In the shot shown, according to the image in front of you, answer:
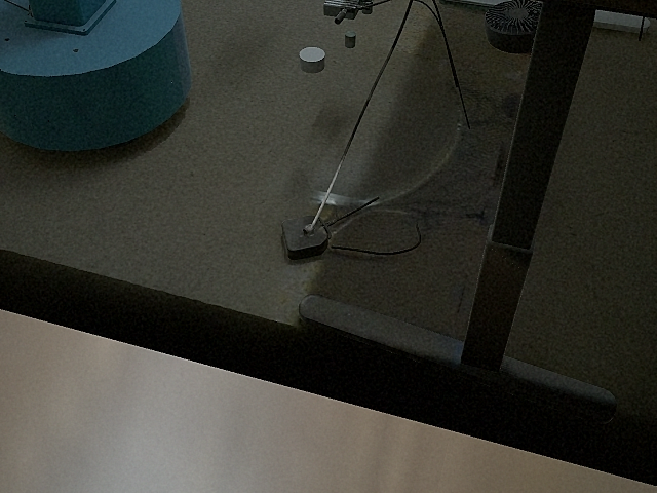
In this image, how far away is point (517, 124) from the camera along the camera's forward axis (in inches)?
44.35

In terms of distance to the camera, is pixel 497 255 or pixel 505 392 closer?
pixel 497 255

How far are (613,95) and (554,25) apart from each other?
1349 mm

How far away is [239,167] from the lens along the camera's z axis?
2.02 meters

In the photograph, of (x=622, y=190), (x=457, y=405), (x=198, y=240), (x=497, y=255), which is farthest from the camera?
(x=622, y=190)

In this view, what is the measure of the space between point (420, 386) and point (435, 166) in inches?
26.57

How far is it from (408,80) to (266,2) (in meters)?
0.62

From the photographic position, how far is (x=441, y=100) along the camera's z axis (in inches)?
87.28

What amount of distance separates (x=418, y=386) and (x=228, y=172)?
0.78 metres

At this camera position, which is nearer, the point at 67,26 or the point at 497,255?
the point at 497,255

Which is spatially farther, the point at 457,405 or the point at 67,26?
the point at 67,26

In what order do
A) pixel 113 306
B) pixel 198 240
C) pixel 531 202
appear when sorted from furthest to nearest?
pixel 198 240 → pixel 113 306 → pixel 531 202

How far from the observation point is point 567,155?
2.05 m

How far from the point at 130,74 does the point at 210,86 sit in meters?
0.40

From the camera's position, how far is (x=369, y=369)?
1.59m

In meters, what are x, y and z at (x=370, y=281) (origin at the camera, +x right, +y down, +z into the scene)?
(0.094, 0.080, 1.754)

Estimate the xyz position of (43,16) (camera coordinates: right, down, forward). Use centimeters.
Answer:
(-71.0, -57.2, 193.9)

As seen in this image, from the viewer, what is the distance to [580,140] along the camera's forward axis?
209.5 cm

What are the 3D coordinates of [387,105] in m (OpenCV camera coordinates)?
(0.167, -0.400, 2.201)

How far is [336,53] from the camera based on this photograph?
237.6 centimetres

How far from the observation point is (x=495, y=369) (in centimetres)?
154.3

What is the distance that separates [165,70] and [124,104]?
0.14 m

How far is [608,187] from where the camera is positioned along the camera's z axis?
6.455 ft
